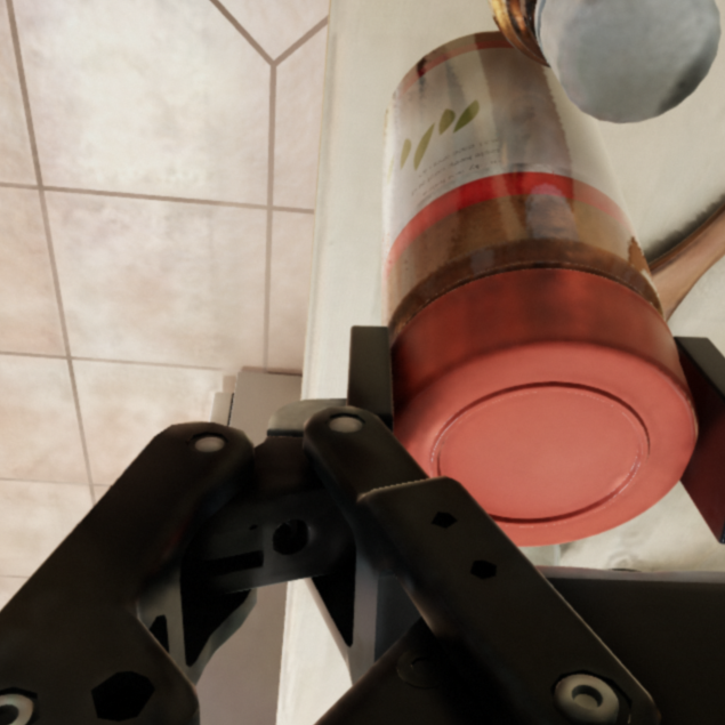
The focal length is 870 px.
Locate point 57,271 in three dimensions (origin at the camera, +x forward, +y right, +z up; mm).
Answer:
(1492, -523, 157)

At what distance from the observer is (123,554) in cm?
9.4

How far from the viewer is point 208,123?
130.9 cm

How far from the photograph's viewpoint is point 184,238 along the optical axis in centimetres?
144.6

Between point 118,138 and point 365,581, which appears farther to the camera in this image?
point 118,138

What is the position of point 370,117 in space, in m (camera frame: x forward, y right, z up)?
(0.314, 0.003, 0.089)

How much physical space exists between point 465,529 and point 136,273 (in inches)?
57.77

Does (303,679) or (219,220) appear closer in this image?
(303,679)

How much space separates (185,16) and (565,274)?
1187mm

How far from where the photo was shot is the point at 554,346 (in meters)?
0.135

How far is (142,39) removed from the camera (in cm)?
122.4

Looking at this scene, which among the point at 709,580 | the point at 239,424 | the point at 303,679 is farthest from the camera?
the point at 239,424

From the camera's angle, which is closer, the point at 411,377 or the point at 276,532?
the point at 276,532

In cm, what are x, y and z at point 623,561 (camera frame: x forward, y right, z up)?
(49.3, 14.8, -11.3)

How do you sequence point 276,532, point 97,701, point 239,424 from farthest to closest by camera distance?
point 239,424 > point 276,532 > point 97,701

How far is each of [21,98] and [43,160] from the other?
101mm

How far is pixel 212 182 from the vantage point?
137.5cm

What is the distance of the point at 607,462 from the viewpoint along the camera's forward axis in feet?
0.501

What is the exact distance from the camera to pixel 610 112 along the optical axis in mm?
155

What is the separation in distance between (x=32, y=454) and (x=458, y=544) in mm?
1859

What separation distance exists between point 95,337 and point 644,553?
1.288 m

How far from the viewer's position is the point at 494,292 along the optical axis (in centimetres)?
14.5

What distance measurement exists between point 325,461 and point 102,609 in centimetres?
3.6
